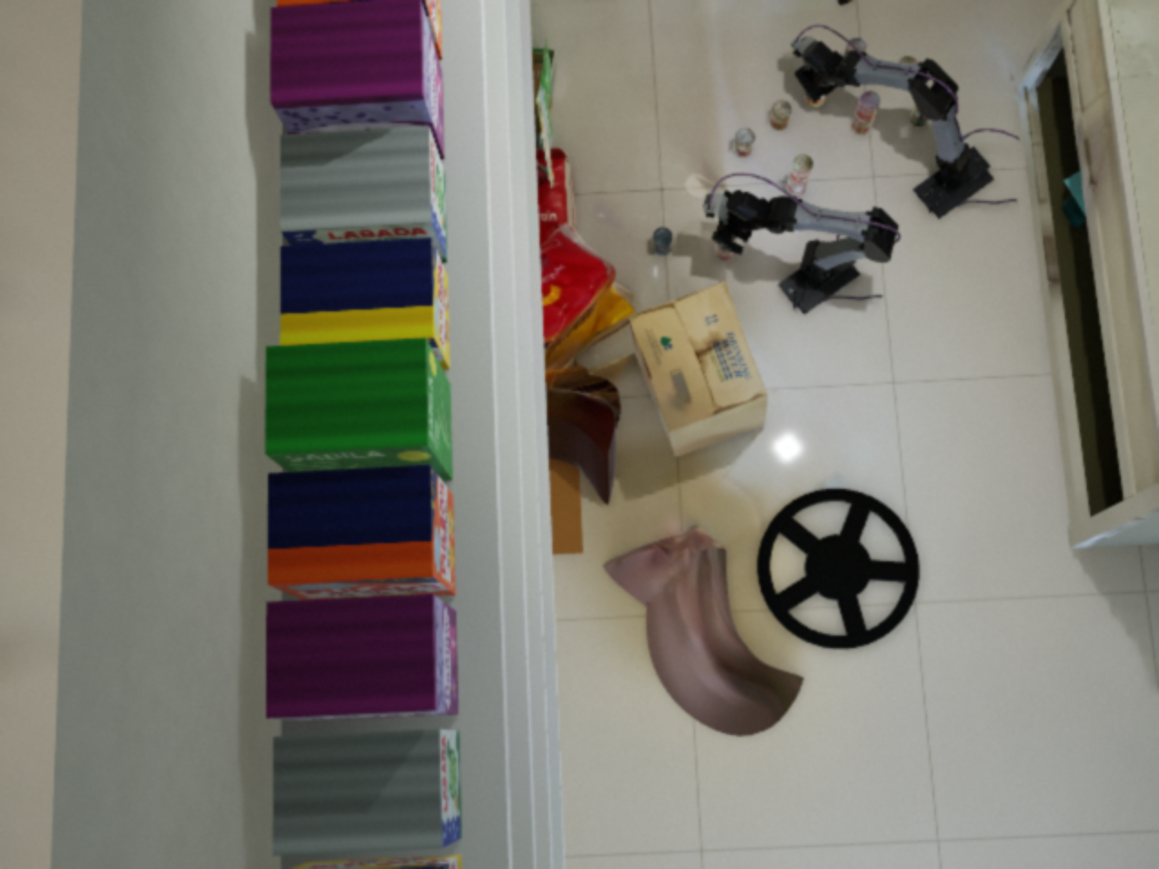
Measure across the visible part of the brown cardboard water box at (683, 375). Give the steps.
Actual size ≈ 25.8 cm
Endpoints: (648, 388), (749, 351)
Size in pixels = √((749 − 648)² + (388 − 351)²) = 108 px
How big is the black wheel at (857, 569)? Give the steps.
Actual size ≈ 41.5 cm
Endpoints: (756, 569), (919, 569)
Size in pixels = 919 − 756 = 163 px
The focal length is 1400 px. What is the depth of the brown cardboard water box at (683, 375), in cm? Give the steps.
Distance = focal length × actual size ÷ size in pixels = 1400 × 25.8 ÷ 108 = 334.4 cm
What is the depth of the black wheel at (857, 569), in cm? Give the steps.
Distance = focal length × actual size ÷ size in pixels = 1400 × 41.5 ÷ 163 = 356.4 cm
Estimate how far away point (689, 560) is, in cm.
355.5
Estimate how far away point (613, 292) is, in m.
3.679
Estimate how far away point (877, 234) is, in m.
3.366
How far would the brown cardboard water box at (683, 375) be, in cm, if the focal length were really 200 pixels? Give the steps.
Distance = focal length × actual size ÷ size in pixels = 200 × 25.8 ÷ 108 = 47.8 cm
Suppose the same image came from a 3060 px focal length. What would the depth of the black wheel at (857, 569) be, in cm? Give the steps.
Distance = focal length × actual size ÷ size in pixels = 3060 × 41.5 ÷ 163 = 779.1 cm
